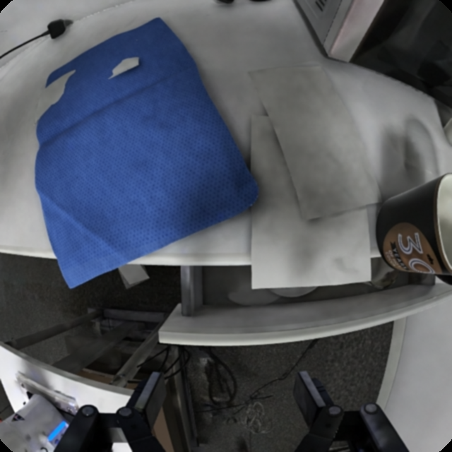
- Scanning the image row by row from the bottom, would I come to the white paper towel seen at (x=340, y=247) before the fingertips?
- No
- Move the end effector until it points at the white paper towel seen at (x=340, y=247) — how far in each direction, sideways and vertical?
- Right: 11 cm / up: 8 cm
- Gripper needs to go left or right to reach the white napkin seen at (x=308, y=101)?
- Right
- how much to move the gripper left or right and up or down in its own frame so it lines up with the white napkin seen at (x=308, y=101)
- Right: 10 cm / up: 26 cm
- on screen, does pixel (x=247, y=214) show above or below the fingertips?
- Above
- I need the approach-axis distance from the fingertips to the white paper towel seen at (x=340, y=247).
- Approximately 7 cm
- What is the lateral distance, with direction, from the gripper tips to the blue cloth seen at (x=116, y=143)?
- Left: 12 cm
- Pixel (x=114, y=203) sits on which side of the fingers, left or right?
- Left
